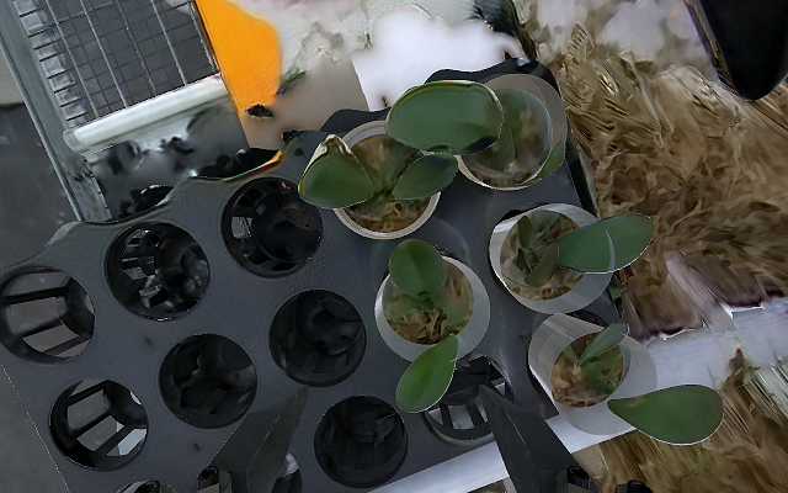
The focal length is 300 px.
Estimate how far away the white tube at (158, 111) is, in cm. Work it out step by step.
True span ≈ 16.4 cm
Edge pixels: (67, 146), (226, 86)
Span in pixels = √((226 - 67)² + (146 - 86)²) = 170 px
Distance = focal length · true span / span in pixels = 300 · 16.4 / 170 = 28.9 cm
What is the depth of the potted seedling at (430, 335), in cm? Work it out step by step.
True span ≈ 7.1 cm
Edge pixels: (375, 304), (464, 354)
Span in pixels = √((464 - 375)² + (354 - 304)²) = 102 px
Distance = focal length · true span / span in pixels = 300 · 7.1 / 102 = 20.9 cm
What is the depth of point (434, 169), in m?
0.192
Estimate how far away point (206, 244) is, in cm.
22.2
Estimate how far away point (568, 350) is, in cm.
22.7
